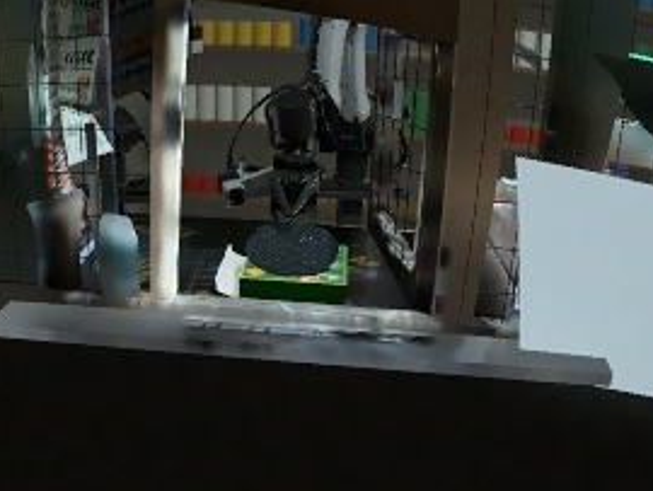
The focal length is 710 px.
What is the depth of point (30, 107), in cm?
82.6
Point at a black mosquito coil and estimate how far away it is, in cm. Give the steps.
Position in the image: (274, 252)
Edges: (244, 250), (337, 250)
Span in the image = 337 - 244 = 93 px
Actual span: about 12.4 cm
Depth = focal length * actual span / span in the image = 710 * 12.4 / 93 = 94.7 cm
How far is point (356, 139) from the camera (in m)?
1.247
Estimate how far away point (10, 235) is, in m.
0.923
